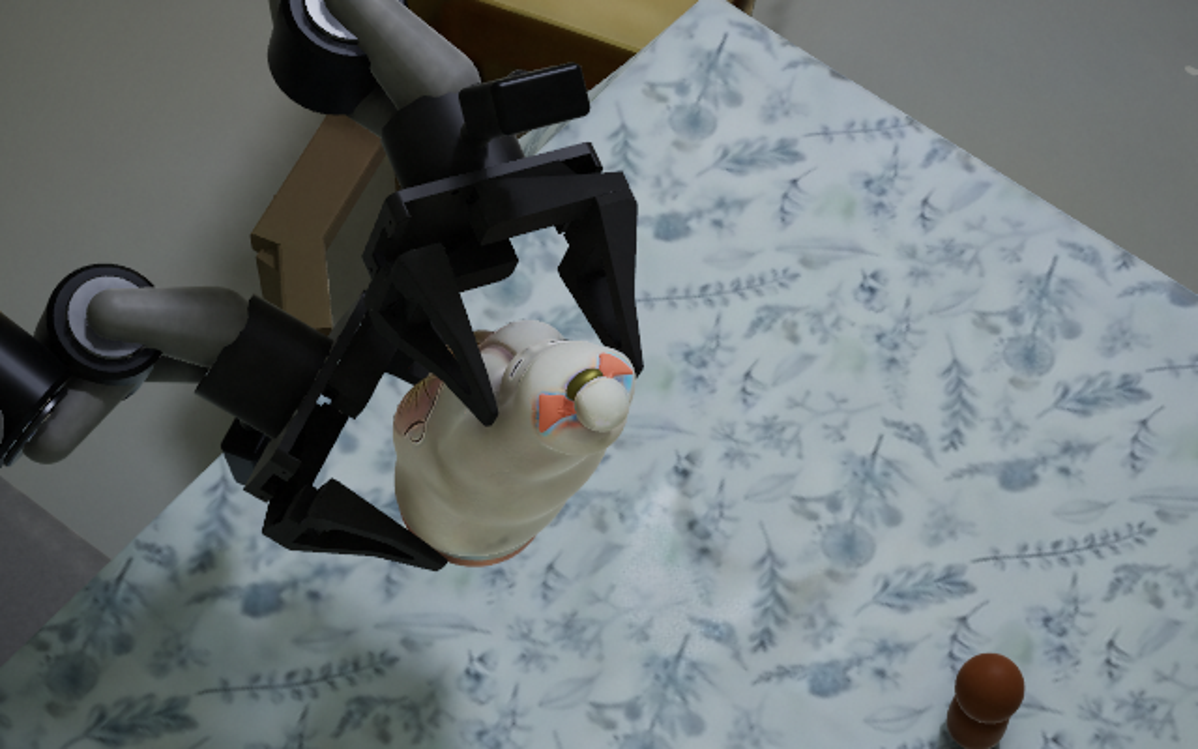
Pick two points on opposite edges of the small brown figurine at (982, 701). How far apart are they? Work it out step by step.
True span ≈ 3.1 cm
Endpoints: (954, 687), (1010, 715)
Apparent span = √((1010 - 954)² + (715 - 687)²) = 63 px
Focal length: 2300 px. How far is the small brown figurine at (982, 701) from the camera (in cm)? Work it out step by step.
Depth = focal length × true span / apparent span = 2300 × 3.1 / 63 = 113.2 cm
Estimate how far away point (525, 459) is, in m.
0.993
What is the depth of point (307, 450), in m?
1.139
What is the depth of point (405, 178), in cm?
102.9
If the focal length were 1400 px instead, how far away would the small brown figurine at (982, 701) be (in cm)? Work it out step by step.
Depth = focal length × true span / apparent span = 1400 × 3.1 / 63 = 68.9 cm
